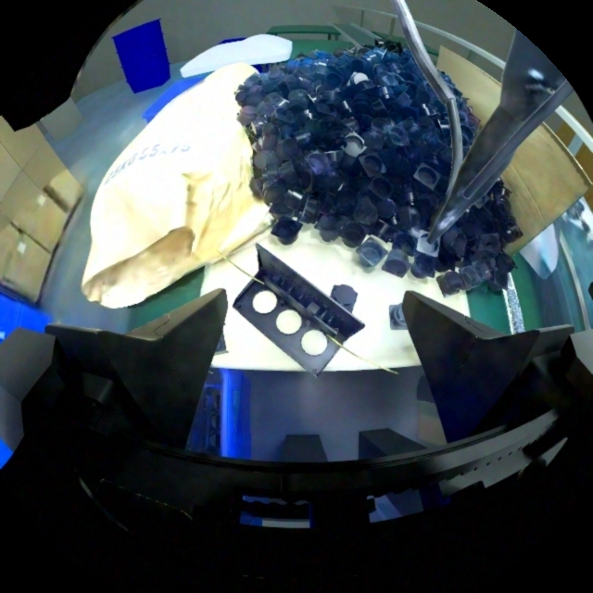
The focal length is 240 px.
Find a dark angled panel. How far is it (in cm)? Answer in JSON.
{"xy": [309, 308], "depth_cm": 33.5}
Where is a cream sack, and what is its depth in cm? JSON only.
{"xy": [210, 182], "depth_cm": 29.9}
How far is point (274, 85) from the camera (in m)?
0.39
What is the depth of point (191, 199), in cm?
28.7
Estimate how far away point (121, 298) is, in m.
0.38
